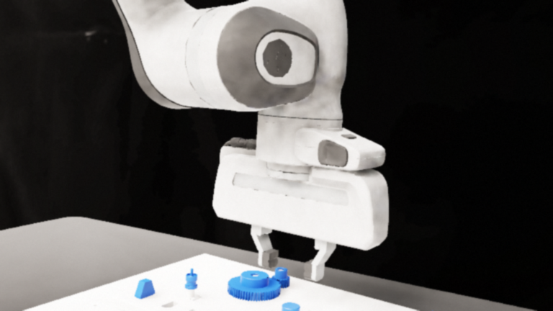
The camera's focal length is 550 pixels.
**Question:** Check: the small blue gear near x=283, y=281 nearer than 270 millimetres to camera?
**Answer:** Nope

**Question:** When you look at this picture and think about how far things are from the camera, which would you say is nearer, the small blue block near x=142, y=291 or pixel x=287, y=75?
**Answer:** pixel x=287, y=75

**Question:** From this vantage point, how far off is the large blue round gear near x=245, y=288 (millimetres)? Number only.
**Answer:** 624

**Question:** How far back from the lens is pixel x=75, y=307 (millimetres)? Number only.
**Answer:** 569

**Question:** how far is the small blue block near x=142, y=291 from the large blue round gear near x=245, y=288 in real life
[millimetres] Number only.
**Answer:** 116

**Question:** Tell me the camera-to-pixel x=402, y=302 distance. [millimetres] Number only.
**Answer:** 656

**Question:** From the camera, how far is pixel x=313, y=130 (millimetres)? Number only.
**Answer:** 524

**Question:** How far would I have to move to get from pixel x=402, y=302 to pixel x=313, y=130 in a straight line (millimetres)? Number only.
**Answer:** 266

